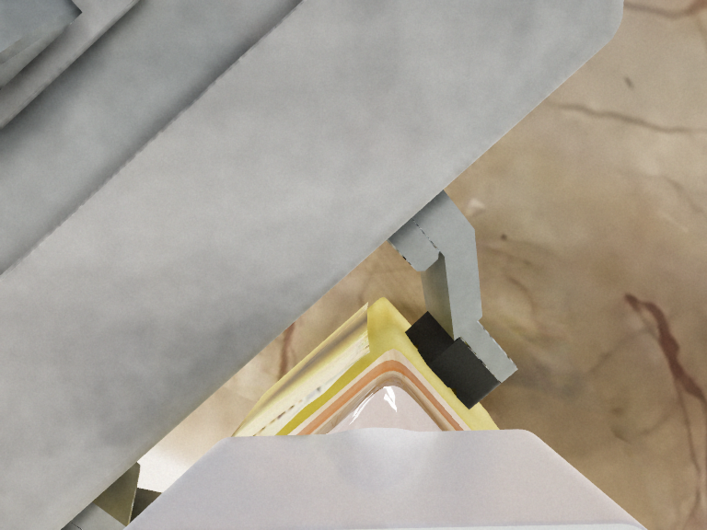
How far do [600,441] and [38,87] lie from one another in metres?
0.193

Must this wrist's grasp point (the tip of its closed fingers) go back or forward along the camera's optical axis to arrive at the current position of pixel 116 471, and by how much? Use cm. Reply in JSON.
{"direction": "forward", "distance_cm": 2.4}

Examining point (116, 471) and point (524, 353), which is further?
point (524, 353)

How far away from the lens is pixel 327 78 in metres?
0.096

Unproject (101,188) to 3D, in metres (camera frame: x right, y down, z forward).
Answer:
(-0.039, -0.012, 0.094)

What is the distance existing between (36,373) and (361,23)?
0.077 meters

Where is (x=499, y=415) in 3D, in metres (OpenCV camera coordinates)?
(0.049, 0.051, 0.204)

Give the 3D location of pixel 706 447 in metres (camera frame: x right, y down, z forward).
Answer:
(0.118, 0.061, 0.203)

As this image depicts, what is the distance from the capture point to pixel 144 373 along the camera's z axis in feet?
0.339

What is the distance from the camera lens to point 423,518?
0.060 m

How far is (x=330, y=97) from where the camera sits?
0.097 m

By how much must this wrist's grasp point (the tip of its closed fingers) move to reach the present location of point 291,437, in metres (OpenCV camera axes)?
(-0.013, -0.021, 0.006)

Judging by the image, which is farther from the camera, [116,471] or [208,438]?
[208,438]

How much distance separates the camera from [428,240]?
11.5cm

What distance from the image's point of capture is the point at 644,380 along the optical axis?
203 millimetres

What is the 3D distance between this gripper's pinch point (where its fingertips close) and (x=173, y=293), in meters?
0.056

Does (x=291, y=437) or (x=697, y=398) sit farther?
(x=697, y=398)

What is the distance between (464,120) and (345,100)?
20mm

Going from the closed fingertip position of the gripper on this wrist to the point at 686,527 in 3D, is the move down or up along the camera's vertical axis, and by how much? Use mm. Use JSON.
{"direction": "down", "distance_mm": 42}

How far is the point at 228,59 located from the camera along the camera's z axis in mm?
95

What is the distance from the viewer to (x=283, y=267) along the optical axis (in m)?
0.103

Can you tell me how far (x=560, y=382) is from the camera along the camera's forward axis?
203 millimetres

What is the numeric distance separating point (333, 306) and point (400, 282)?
0.079 ft

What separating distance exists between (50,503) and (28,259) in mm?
45

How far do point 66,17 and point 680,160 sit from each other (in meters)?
0.188
